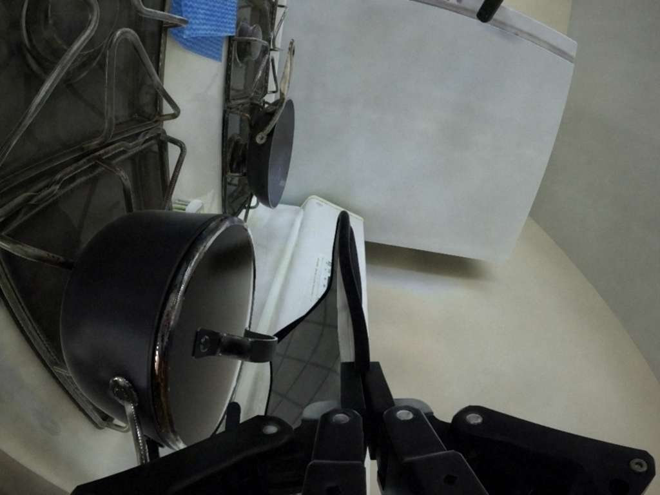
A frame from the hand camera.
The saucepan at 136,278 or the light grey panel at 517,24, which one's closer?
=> The saucepan.
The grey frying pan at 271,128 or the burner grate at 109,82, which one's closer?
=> The burner grate.
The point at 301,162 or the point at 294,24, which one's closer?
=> The point at 294,24.
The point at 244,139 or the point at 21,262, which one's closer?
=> The point at 21,262.
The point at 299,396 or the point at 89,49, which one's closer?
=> The point at 89,49.
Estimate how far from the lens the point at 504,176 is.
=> Looks like 29.6 inches.
